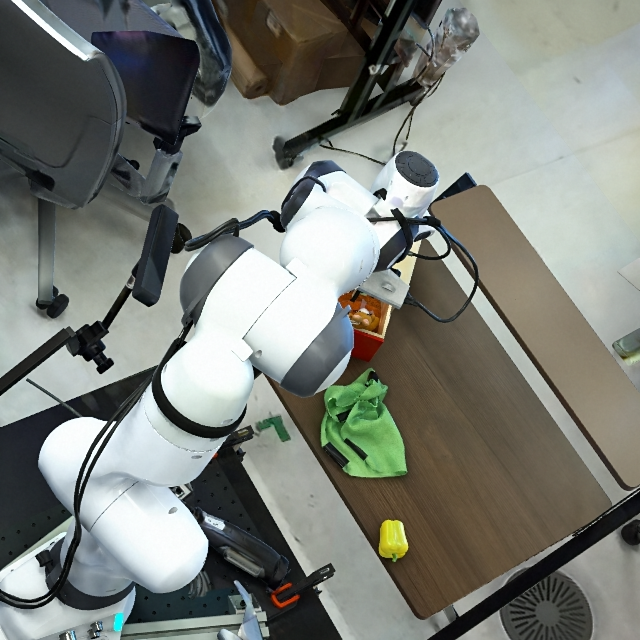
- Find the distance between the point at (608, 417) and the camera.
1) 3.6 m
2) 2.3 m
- 2) 2.3 m
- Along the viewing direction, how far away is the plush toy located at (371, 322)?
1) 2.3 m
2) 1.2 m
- 1) 2.3 m
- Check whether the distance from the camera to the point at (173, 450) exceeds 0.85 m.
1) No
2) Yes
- 2) Yes
